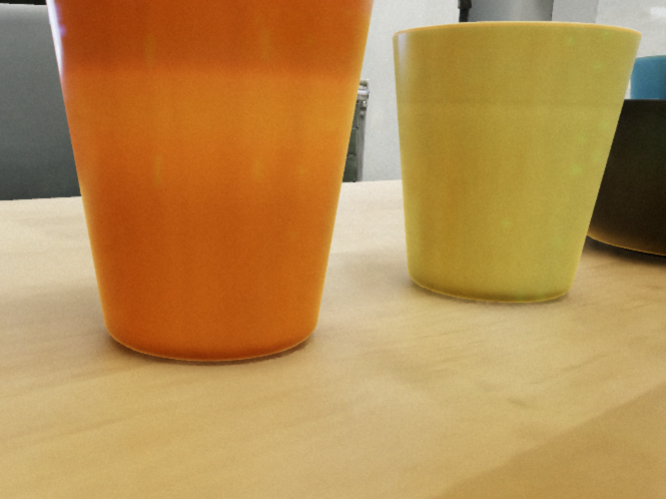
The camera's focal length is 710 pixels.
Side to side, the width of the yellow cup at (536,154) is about 6.3 centimeters.
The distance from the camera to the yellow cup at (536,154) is 20.9 centimeters.
